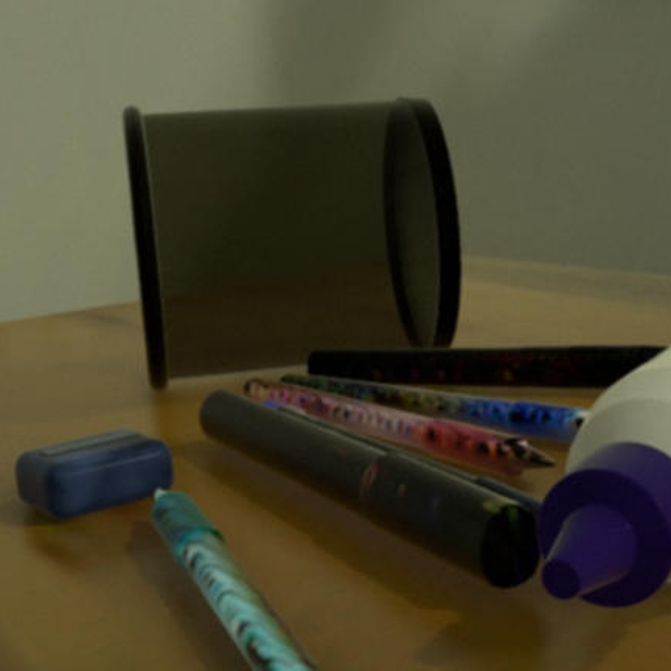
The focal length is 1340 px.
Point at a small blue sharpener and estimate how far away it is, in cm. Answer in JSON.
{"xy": [98, 476], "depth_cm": 29.4}
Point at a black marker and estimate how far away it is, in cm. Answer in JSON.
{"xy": [339, 466], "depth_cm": 27.6}
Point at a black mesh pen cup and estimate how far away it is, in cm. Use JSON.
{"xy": [364, 194], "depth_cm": 39.5}
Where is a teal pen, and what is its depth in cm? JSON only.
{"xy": [190, 547], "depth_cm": 24.5}
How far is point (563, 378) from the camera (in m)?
0.37
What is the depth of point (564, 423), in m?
0.32
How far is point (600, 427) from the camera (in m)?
0.22
